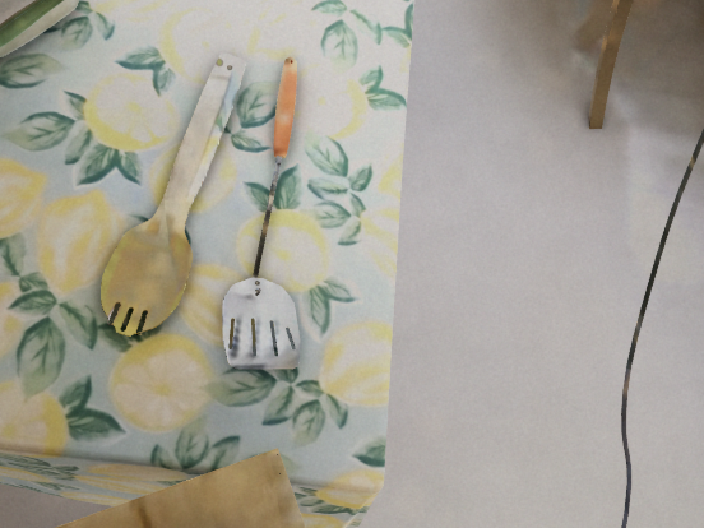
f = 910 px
the depth at the spot at column 288, row 490?
Approximately 65.3 centimeters
From this vantage point, how far off is the wooden slotted utensil at pixel column 144, row 255?
Approximately 74.8 centimeters
How far from the spot at column 643, row 344 is the wooden slotted utensil at pixel column 144, row 255?
Approximately 117.4 centimeters
